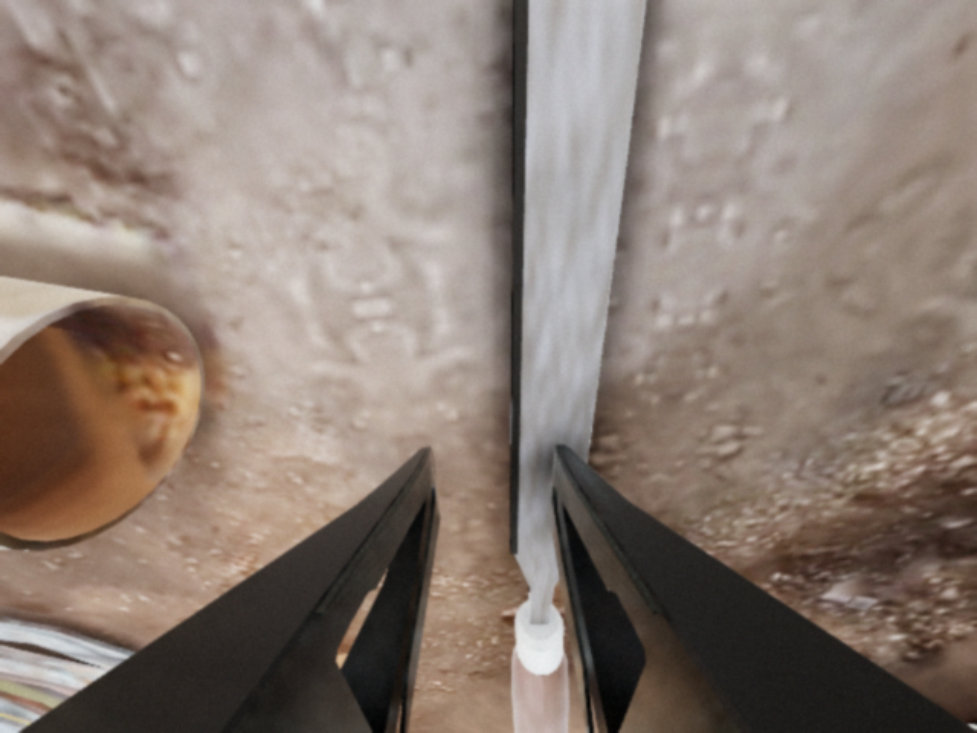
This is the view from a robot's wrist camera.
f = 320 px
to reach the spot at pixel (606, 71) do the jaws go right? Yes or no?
yes
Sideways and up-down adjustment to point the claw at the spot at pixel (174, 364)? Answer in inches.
4 in to the left, 1 in up
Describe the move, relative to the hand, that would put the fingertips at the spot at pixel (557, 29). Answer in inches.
0 in to the right, 4 in up, 0 in forward
